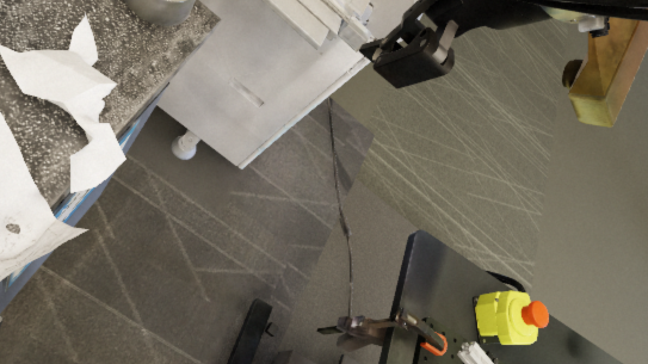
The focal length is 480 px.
Pixel <140, 320> sits 4.2 feet from the camera.
The camera sees pixel <13, 213> at a depth of 1.4 feet.
Of pixel <452, 352> and pixel <134, 146>, the one sitting further away is pixel <134, 146>.
Comparing how far pixel <155, 125> and pixel <112, 297> are from the camera, the nearer is pixel <112, 297>.
The image puts pixel <294, 284> at a depth of 5.2 feet.
